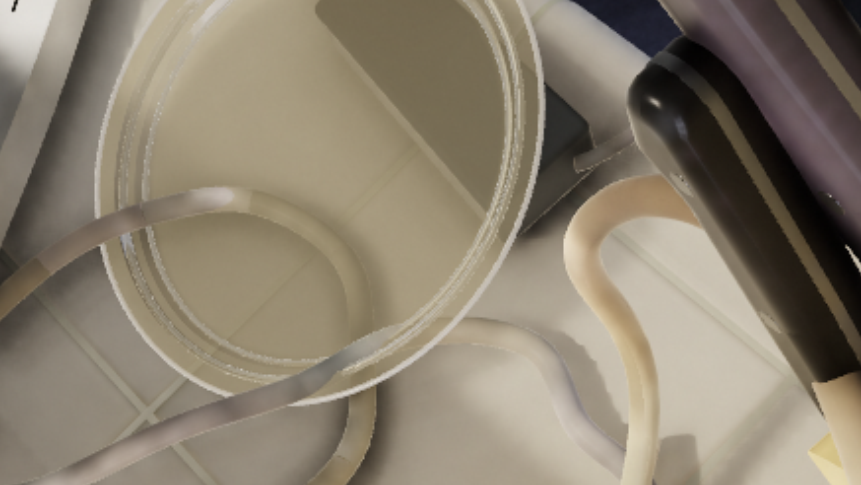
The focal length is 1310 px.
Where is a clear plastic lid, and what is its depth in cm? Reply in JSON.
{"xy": [410, 160], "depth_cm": 42.9}
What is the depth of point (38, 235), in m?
0.487
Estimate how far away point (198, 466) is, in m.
0.442
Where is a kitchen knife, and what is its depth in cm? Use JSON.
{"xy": [696, 119], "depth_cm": 16.6}
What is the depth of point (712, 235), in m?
0.187
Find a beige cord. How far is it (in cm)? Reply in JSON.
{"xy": [361, 403], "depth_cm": 42.3}
